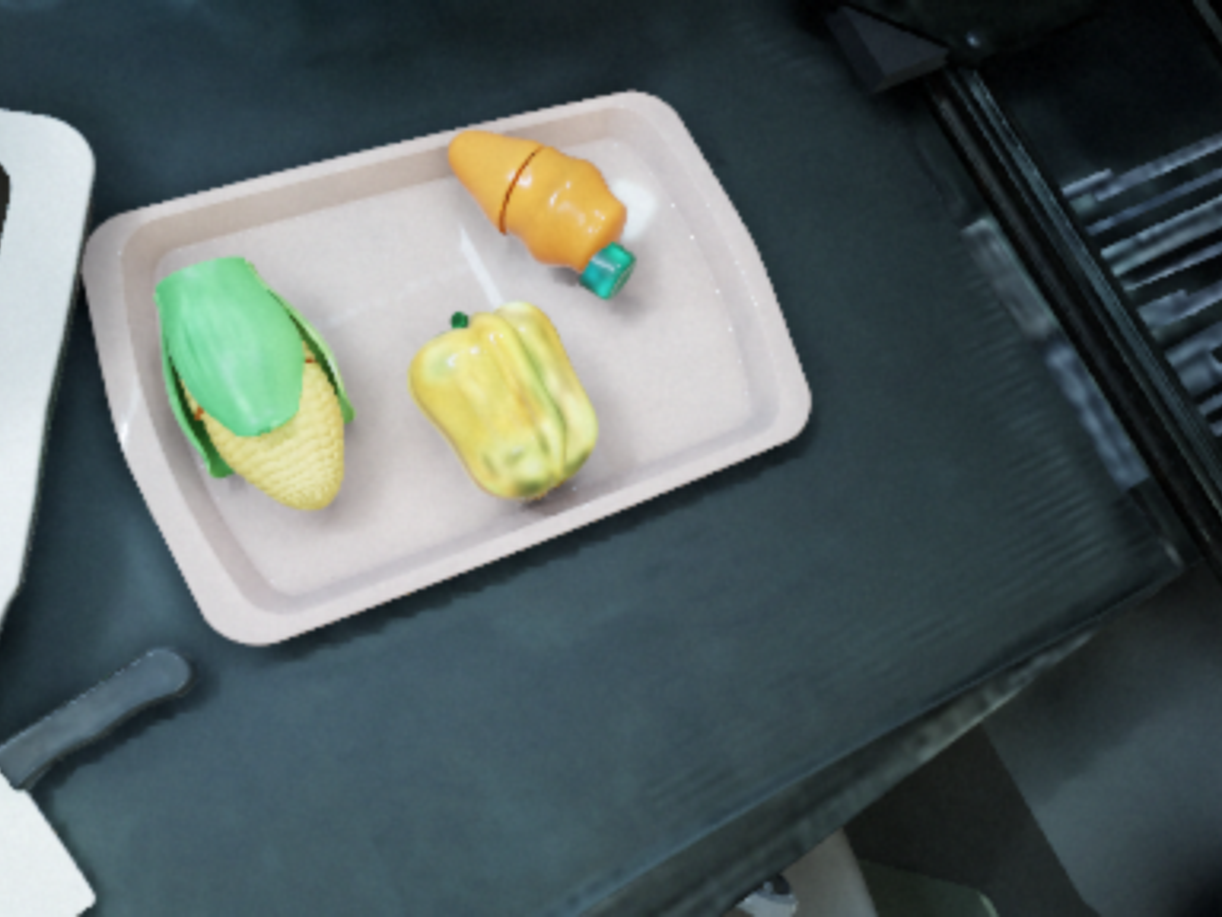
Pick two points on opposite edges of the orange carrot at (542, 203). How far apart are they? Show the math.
Physical span ≈ 3.3 cm
Opposite edges: (521, 241), (570, 156)
Span in pixels = √((570 − 521)² + (241 − 156)²) = 98 px
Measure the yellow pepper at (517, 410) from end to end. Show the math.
Physical span ≈ 6.4 cm
Opposite edges: (450, 318), (568, 480)
Span in pixels = √((568 − 450)² + (480 − 318)²) = 200 px
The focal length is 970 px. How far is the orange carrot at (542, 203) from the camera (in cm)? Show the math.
Distance = focal length × physical span ÷ span in pixels = 970 × 3.3 ÷ 98 = 32.7 cm
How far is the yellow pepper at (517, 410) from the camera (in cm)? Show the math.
Distance = focal length × physical span ÷ span in pixels = 970 × 6.4 ÷ 200 = 31.0 cm
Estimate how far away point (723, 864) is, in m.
0.320
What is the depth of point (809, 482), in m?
0.363
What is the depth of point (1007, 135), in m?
0.412
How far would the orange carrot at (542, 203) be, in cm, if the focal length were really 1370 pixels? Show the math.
Distance = focal length × physical span ÷ span in pixels = 1370 × 3.3 ÷ 98 = 46.1 cm
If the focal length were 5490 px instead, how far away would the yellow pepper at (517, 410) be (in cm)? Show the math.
Distance = focal length × physical span ÷ span in pixels = 5490 × 6.4 ÷ 200 = 175.7 cm
